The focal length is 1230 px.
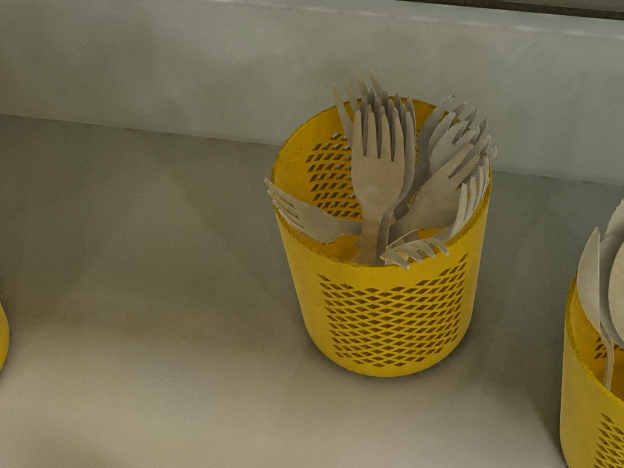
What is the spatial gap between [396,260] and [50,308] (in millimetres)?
217

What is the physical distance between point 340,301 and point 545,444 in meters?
0.119

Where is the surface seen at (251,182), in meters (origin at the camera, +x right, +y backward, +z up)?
(-0.033, -0.672, 0.028)

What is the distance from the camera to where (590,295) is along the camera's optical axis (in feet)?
1.543

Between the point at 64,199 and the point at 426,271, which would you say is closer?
the point at 426,271

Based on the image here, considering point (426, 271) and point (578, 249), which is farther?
point (578, 249)

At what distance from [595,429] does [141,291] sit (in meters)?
0.251

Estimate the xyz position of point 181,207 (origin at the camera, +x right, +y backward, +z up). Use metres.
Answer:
(-0.071, -0.666, 0.014)

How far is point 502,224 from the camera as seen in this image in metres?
0.642

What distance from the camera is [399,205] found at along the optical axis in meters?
0.569

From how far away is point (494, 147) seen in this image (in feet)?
1.654

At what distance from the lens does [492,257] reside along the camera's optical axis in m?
0.630

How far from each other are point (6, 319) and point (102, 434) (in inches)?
3.34

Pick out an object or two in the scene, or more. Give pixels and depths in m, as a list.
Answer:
- fork [464,219]: 0.506 m

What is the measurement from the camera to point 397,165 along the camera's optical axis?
53.0 centimetres

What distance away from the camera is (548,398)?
579mm

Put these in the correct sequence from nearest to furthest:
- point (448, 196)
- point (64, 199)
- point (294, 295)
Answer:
point (448, 196) < point (294, 295) < point (64, 199)

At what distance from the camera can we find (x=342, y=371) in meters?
0.597
